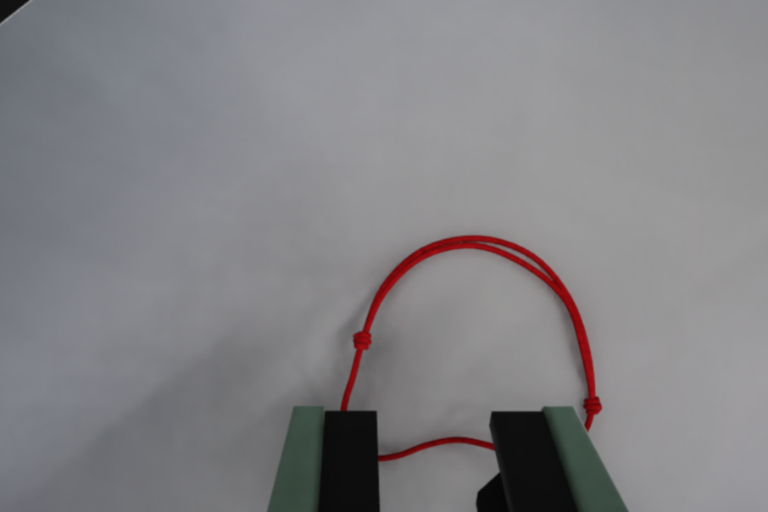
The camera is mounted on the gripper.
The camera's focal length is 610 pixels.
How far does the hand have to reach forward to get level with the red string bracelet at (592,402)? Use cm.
3.4 cm or so.

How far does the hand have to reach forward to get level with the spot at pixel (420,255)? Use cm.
5.0 cm or so.

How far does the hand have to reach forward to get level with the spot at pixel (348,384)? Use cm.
2.9 cm or so.

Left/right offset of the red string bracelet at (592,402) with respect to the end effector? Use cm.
Maybe 3.9 cm to the right.

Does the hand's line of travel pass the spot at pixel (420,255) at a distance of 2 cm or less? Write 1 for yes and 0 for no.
1

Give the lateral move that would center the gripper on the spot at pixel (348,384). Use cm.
About 1.3 cm to the left, I think.

